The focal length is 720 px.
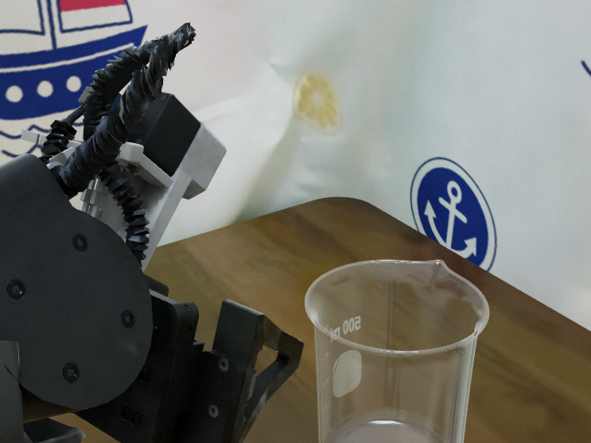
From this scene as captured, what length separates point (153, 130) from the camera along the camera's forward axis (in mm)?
299

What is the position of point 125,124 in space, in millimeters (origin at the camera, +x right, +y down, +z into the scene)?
(-47, -27, 198)

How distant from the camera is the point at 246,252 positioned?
699mm

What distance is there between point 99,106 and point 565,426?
374 millimetres

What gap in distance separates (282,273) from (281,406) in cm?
17.9

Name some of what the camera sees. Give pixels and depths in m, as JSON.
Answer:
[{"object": "large clear glass beaker", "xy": [410, 359], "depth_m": 0.359}]

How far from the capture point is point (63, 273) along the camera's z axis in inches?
7.80

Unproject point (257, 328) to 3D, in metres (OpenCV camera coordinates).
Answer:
(-0.016, 0.044, 0.299)

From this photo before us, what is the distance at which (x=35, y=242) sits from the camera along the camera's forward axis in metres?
0.194

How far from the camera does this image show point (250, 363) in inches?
11.87

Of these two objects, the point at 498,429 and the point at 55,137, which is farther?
the point at 498,429

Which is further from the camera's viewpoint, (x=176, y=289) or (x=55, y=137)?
(x=176, y=289)

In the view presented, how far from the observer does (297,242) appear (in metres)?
0.715

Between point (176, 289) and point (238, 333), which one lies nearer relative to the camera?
point (238, 333)

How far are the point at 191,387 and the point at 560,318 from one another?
0.385m

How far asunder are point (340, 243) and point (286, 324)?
0.474ft

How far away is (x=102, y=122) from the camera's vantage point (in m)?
0.202

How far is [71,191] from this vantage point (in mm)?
213
